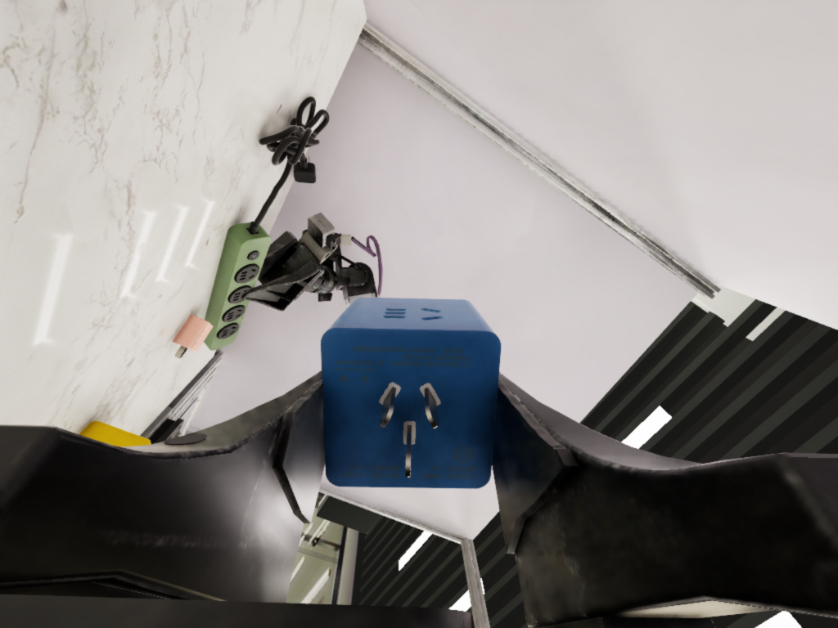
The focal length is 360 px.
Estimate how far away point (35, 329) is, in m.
0.224
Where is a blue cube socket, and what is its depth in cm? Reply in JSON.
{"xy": [433, 417], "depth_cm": 10.5}
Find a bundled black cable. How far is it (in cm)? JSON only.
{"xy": [292, 145], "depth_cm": 45.1}
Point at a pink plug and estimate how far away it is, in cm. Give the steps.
Pixel: (190, 331)
Opposite edges: (177, 357), (202, 318)
Apparent size = √((202 − 177)² + (357 − 318)²) = 46 px
True size ≈ 6.0 cm
Depth = focal length × true size / apparent size = 360 × 6.0 / 46 = 47.0 cm
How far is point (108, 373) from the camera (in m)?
0.349
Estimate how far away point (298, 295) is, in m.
0.621
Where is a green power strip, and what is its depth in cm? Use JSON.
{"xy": [228, 289], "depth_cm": 50.4}
